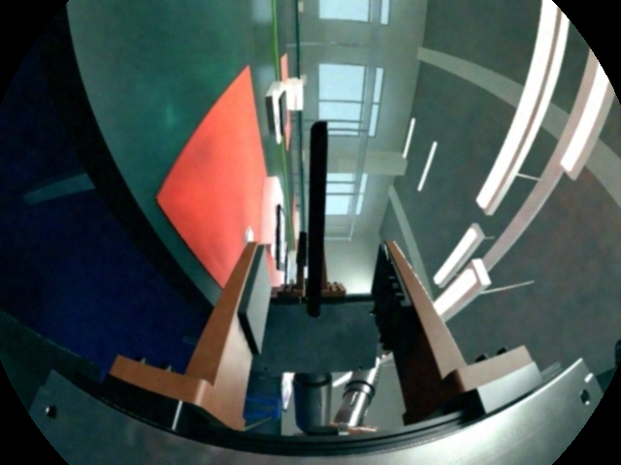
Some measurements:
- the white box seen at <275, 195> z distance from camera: 54.8 cm
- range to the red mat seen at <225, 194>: 29.9 cm
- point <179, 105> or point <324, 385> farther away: Point <324, 385>
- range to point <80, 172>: 29.5 cm
